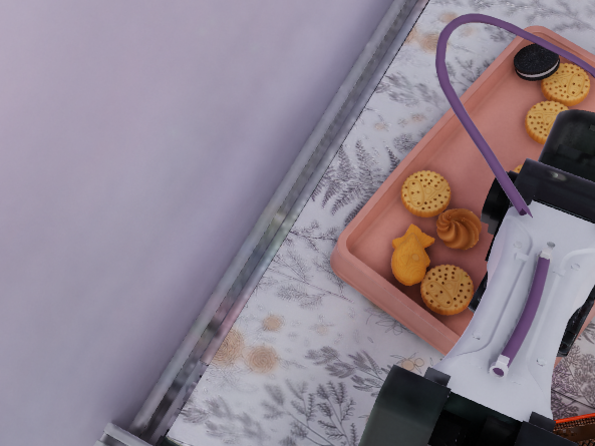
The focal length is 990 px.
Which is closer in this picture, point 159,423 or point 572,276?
point 572,276

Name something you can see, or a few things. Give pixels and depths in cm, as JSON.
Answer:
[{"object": "orange fish shaped cookie", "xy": [411, 266], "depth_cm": 94.1}, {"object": "swirl cookie", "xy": [451, 226], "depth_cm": 96.1}, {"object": "round cookie", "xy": [566, 91], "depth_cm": 102.6}]

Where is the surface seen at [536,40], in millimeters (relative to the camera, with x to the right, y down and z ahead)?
(177, -135, 738)

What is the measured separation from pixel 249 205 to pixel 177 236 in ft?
0.513

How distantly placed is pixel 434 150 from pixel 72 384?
16.99 inches

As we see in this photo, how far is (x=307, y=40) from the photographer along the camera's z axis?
38.97 inches

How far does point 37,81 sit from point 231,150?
0.343 metres

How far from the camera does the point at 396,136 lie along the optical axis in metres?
1.052

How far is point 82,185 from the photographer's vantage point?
70.2 centimetres

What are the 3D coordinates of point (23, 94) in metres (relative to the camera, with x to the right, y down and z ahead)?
(-0.164, -0.077, 0.592)

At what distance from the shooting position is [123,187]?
0.761 metres

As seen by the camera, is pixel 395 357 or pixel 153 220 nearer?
pixel 153 220

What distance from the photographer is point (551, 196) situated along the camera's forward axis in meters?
0.607

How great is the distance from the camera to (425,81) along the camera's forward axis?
1.081 m

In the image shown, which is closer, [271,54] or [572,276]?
[572,276]

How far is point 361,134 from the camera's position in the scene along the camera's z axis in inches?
41.60

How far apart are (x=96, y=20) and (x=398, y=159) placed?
47.5cm

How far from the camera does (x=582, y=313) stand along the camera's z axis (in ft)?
2.603
